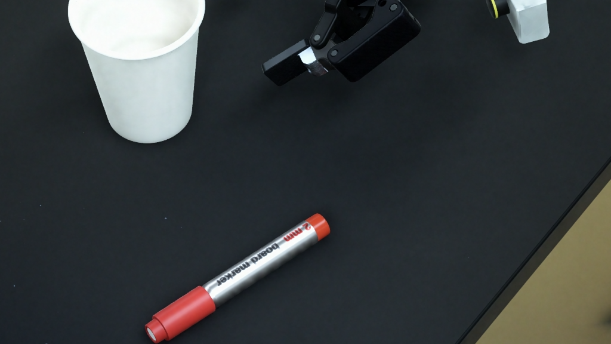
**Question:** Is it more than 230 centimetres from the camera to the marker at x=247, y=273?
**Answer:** No.

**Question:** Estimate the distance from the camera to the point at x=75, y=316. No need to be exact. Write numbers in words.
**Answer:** One hundred twelve centimetres.

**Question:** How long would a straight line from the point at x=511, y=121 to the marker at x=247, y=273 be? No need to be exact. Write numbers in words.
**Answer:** Twenty-three centimetres.

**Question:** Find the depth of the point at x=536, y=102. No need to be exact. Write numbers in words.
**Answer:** One hundred twenty-two centimetres.

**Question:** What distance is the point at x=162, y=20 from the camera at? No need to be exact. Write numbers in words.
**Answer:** One hundred twenty centimetres.

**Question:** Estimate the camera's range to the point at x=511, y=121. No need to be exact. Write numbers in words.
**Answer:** One hundred twenty-one centimetres.

